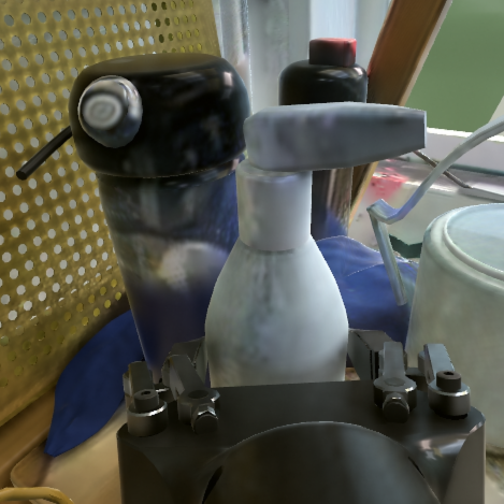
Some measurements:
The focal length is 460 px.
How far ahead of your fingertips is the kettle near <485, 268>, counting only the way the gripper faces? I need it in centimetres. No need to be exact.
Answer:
3
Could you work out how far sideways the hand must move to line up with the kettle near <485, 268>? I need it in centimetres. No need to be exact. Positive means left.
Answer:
-12
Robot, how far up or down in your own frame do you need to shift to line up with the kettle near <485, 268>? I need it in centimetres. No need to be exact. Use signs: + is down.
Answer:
-3
